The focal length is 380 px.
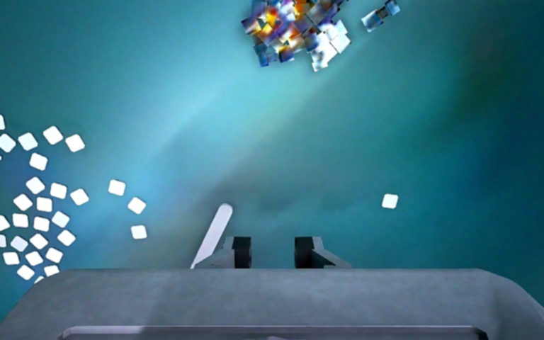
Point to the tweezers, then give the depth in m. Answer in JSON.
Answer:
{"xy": [222, 211], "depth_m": 0.248}

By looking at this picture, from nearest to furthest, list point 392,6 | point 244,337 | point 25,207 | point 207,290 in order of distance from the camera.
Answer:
point 244,337 → point 207,290 → point 392,6 → point 25,207

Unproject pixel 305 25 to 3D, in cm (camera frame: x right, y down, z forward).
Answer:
(1.9, -8.0, 21.1)

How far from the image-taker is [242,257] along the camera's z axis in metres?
0.200

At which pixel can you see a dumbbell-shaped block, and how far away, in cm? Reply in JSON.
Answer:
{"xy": [377, 16], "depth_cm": 21.0}

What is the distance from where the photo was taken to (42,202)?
9.70 inches

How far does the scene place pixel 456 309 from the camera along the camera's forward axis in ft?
0.457

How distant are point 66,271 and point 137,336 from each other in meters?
0.055

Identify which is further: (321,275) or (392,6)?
(392,6)

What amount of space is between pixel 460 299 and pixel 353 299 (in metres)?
0.041

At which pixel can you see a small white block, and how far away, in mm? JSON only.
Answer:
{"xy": [54, 134], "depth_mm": 232}

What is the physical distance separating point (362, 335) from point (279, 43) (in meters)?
0.158

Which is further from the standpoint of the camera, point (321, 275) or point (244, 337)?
point (321, 275)

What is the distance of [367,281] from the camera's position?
15.5 centimetres

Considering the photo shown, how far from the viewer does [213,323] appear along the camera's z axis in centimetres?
13.2

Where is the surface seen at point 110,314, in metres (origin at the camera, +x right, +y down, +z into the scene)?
(-0.058, 0.052, 0.137)

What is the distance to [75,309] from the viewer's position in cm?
13.9

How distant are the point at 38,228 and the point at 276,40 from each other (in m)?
0.198

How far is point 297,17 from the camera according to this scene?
0.697 ft

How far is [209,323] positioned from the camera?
0.435 ft
